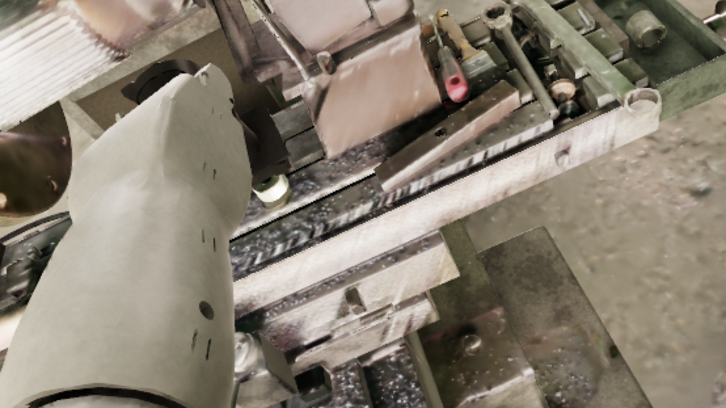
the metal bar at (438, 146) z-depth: 0.673 meters
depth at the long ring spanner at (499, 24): 0.768 meters
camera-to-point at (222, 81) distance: 0.502 meters
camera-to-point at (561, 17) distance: 0.730 meters
